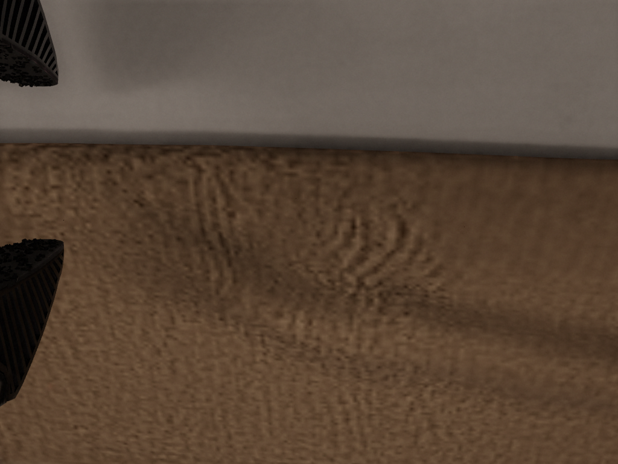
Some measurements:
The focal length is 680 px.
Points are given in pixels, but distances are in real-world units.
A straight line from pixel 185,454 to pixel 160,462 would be 0.014 meters long.
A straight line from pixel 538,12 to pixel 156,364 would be 0.187 meters long.
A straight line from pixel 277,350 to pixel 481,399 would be 0.082 meters long.
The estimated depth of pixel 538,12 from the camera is 0.191 meters.
